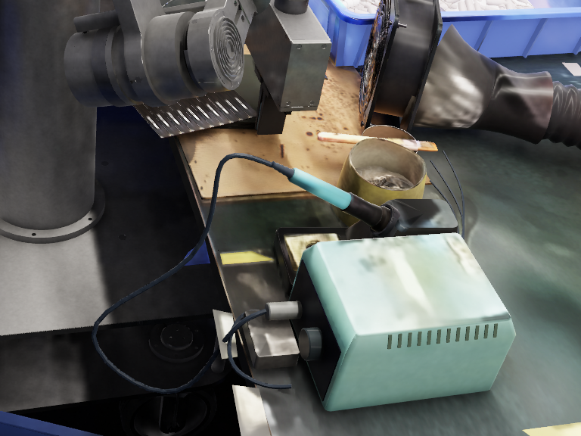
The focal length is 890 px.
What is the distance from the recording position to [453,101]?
104.9cm

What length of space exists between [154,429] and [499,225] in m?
0.79

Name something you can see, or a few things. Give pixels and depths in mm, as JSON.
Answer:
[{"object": "teal soldering station", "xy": [442, 325], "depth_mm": 734}, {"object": "black fume fan", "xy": [400, 48], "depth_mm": 1017}]

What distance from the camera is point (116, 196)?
142.3cm

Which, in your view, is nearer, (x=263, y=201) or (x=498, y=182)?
(x=263, y=201)

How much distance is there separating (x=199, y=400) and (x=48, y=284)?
1.267 ft

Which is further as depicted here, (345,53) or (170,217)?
(170,217)

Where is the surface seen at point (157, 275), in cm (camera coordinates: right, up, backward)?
(-19.5, -8.4, -130.1)

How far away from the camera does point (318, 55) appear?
90.5cm

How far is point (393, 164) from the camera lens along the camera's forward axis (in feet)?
3.26

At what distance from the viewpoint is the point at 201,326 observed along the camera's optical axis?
57.27 inches

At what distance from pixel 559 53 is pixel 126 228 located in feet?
2.35

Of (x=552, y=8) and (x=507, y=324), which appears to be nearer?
(x=507, y=324)

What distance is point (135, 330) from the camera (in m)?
1.43

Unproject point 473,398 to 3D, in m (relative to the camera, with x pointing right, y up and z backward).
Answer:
(0.164, -0.162, -0.797)

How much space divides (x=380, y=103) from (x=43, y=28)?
431 millimetres

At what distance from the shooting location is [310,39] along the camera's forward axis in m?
0.90

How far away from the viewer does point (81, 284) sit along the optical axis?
1.26 meters
